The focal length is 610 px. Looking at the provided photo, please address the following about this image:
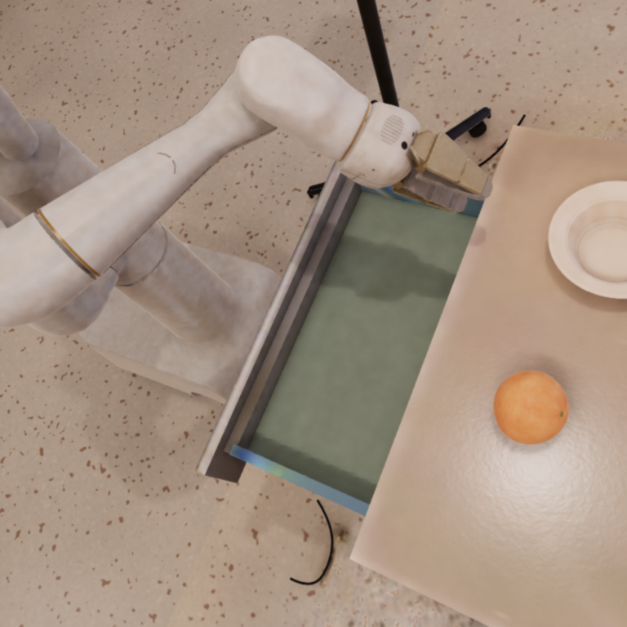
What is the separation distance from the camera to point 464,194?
69.2 centimetres

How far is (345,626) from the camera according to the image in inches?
56.54

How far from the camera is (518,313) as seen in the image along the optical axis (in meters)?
0.75

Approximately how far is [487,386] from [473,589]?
8.95 inches

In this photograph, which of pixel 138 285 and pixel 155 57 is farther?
pixel 155 57

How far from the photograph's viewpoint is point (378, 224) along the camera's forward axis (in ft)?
3.57

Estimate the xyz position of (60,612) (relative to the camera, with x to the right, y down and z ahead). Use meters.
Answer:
(-0.686, 0.812, 1.644)

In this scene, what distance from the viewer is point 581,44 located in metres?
1.83

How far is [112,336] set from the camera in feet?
5.22

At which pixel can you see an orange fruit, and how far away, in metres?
(521, 399), 0.639 metres

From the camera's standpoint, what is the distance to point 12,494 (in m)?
1.82

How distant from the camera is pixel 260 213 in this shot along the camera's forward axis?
1.93 metres

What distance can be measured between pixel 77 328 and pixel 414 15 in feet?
5.39

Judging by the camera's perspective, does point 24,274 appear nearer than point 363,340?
Yes

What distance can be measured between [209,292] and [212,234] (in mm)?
647

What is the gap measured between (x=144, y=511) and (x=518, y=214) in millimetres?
1338

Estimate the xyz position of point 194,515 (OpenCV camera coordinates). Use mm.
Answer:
(-321, 546, 1637)

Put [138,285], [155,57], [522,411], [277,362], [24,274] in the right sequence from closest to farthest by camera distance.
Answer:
[24,274], [522,411], [277,362], [138,285], [155,57]
